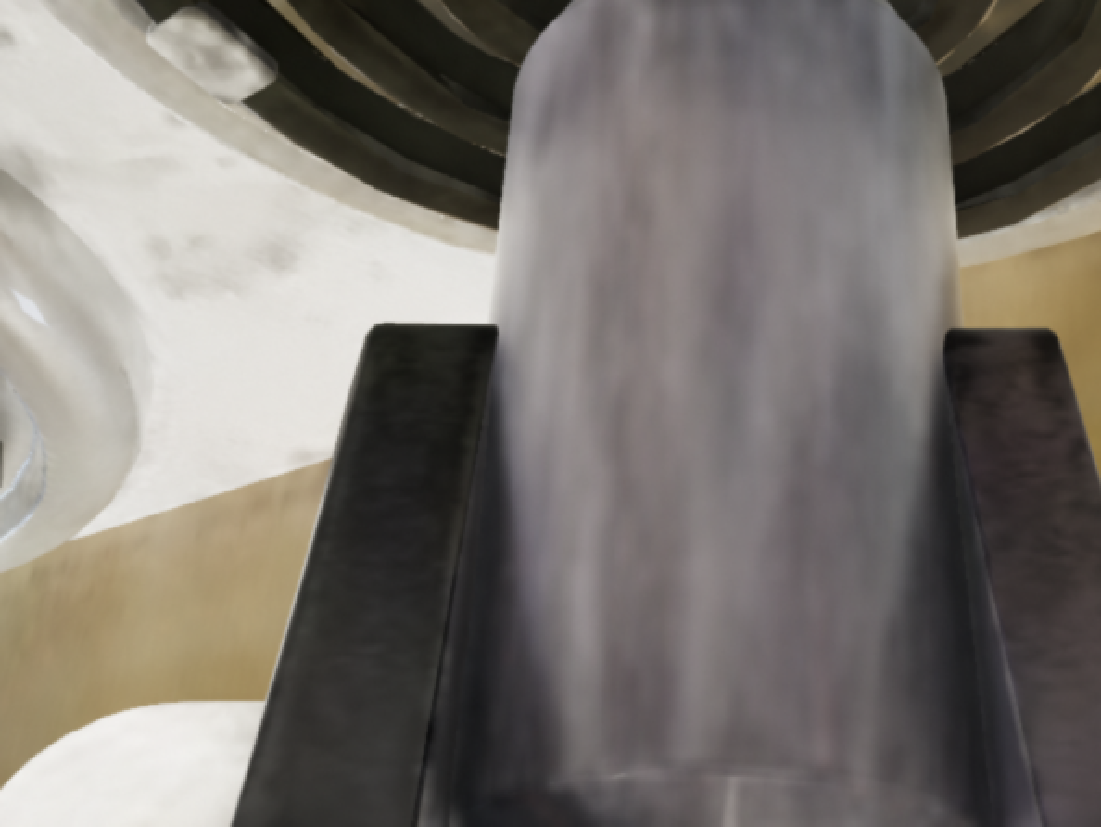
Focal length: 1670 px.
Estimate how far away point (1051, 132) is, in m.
0.15
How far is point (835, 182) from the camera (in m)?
0.09
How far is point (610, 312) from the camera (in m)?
0.09
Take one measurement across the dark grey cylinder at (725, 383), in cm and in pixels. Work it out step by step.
Physical span ≈ 2.4 cm
Endpoints: (493, 383), (944, 383)
Span in the image = 944 - 493 = 451 px
